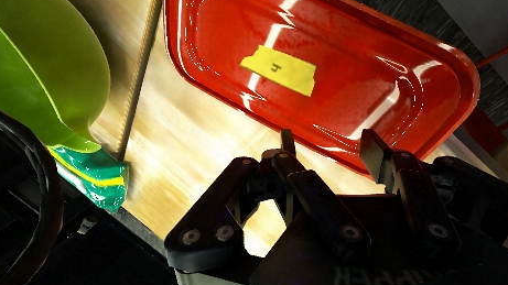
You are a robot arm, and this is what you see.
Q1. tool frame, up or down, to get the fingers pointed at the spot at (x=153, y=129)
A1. It's down in the gripper's frame.

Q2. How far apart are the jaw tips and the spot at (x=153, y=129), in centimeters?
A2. 26 centimeters, roughly.

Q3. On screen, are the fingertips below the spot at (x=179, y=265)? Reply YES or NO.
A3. NO.

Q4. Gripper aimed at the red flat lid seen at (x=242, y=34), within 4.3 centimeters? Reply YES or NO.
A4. NO

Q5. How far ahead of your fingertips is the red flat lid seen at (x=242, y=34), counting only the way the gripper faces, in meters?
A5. 0.04 meters.

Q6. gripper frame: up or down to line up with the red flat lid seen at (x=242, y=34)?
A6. Move up.

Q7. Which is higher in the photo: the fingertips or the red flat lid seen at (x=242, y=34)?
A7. In the photo, the red flat lid seen at (x=242, y=34) appears higher than the fingertips.

